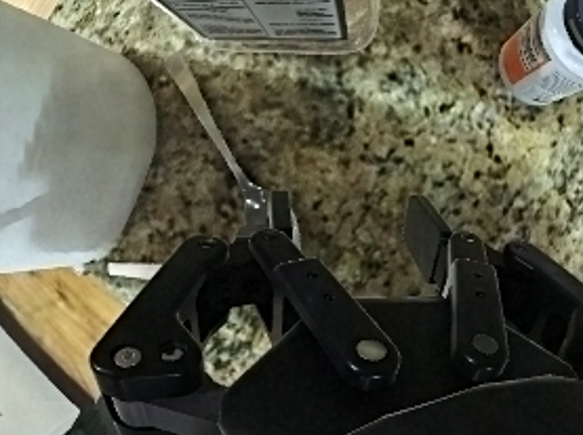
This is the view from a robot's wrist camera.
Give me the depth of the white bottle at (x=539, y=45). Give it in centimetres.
Around 17.0 centimeters

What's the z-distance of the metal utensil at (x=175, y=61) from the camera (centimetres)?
Around 27.4 centimeters

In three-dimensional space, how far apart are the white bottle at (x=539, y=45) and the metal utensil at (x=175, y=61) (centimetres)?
Around 23.4 centimeters

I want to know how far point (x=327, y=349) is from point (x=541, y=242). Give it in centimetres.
Around 23.1 centimeters

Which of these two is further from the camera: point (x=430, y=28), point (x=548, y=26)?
Point (x=430, y=28)

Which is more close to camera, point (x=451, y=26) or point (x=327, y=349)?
Point (x=327, y=349)

